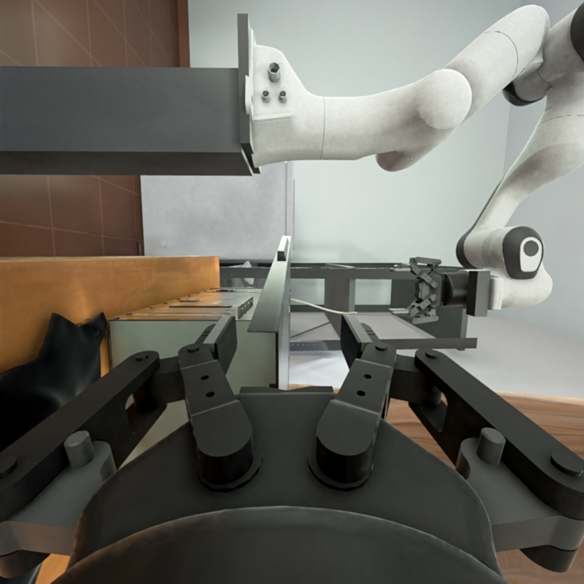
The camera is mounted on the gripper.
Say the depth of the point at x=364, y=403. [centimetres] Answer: Approximately 7.0 centimetres.
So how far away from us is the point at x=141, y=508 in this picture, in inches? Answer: Approximately 2.0 inches.
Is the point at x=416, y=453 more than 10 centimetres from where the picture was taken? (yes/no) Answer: No.
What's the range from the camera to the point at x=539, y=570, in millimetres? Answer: Approximately 365 millimetres.
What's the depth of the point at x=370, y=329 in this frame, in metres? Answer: Approximately 0.139 metres.
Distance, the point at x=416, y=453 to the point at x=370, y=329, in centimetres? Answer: Approximately 8.0 centimetres.
